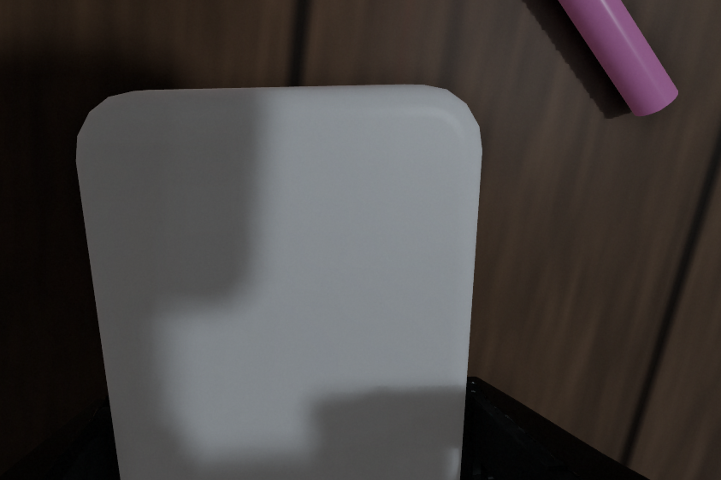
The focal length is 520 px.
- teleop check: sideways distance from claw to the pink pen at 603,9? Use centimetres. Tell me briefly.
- About 5.8 cm to the right, I think.
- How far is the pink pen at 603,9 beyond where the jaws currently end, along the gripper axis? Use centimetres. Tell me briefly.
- About 2.8 cm.
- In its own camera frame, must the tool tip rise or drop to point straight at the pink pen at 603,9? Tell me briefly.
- Should be up.
